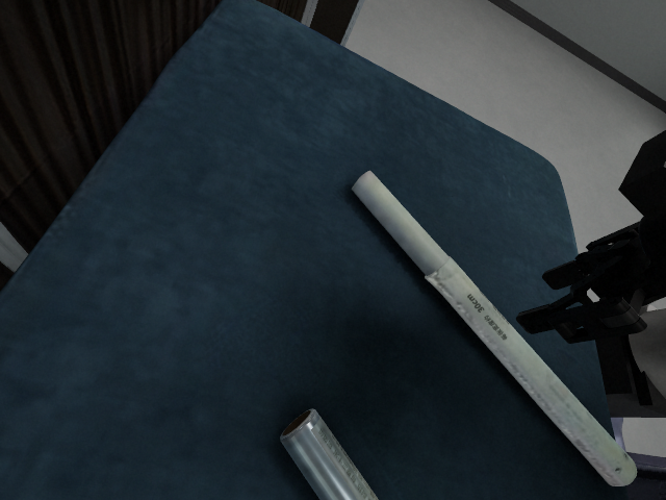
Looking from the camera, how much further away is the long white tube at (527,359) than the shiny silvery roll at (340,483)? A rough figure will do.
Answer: 13 centimetres
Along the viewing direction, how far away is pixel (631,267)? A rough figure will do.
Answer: 26 centimetres
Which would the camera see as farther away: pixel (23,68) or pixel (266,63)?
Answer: Pixel (266,63)
